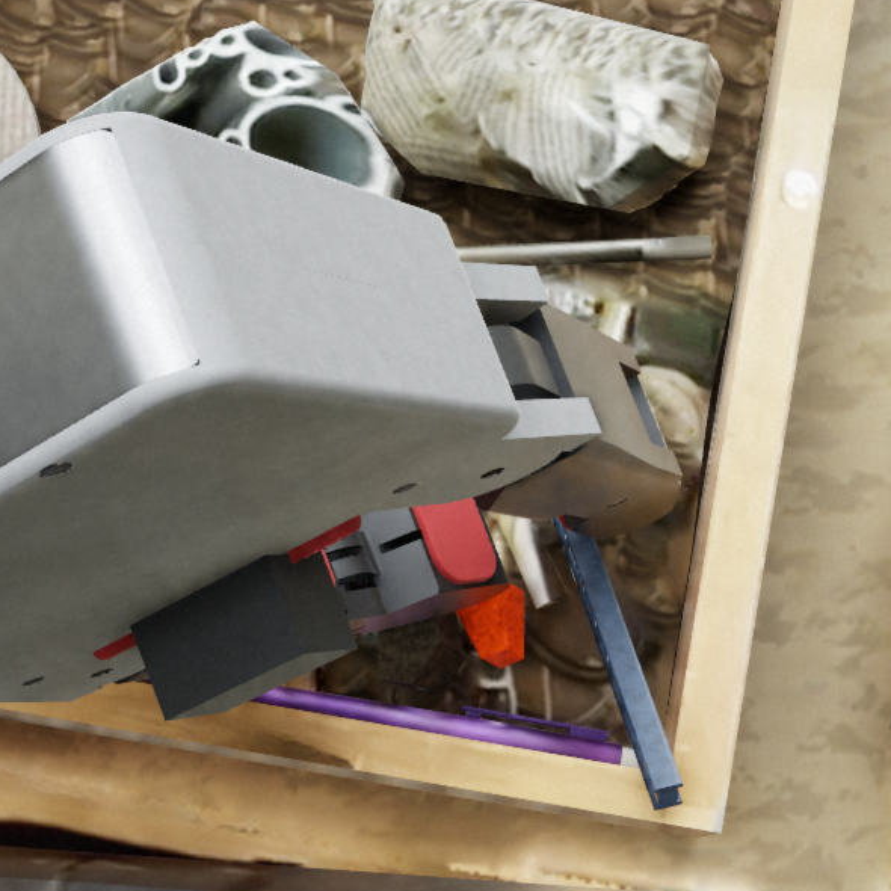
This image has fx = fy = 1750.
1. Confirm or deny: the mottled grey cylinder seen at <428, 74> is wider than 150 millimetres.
no
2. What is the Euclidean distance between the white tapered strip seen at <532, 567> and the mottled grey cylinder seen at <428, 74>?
about 159 millimetres
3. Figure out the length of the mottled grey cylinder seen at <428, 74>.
about 115 millimetres
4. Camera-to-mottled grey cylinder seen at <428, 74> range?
about 554 millimetres
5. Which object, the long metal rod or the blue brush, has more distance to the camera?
the long metal rod
